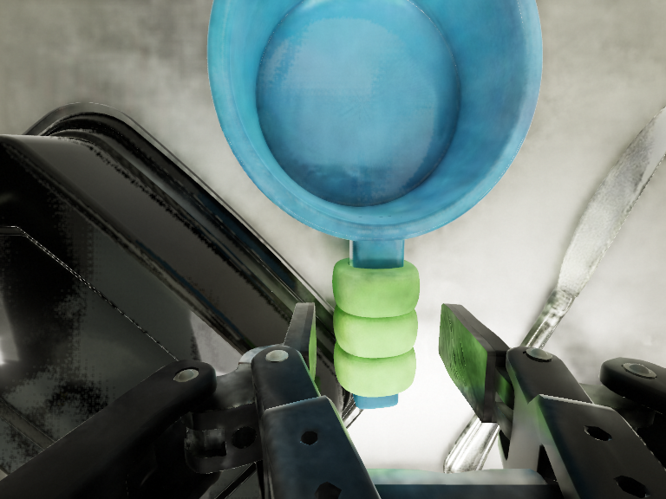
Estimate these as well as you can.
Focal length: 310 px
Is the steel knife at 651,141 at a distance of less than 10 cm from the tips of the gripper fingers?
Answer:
no
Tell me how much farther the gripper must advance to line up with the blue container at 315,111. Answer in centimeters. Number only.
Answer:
4.2
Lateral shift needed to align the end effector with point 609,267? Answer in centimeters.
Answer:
12.6 right
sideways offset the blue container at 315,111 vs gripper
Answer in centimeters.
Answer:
2.6 left
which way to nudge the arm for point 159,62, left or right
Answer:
left
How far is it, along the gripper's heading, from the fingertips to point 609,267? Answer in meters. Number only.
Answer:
0.044
